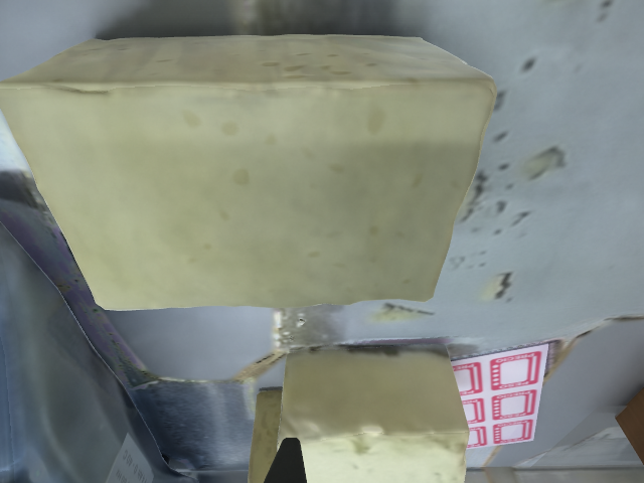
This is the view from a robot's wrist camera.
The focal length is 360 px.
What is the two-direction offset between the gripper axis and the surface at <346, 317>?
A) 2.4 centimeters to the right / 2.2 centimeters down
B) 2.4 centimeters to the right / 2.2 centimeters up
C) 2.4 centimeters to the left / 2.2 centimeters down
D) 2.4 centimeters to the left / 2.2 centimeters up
A) 2.4 centimeters to the right / 2.2 centimeters down
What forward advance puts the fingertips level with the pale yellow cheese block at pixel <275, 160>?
0.6 centimeters.
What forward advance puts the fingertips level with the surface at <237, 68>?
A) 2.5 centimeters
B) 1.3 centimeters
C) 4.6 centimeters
B) 1.3 centimeters
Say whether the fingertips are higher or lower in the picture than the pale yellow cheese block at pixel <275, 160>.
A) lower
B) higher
A) lower
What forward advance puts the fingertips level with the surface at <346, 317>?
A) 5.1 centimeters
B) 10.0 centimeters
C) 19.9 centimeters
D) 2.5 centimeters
B) 10.0 centimeters
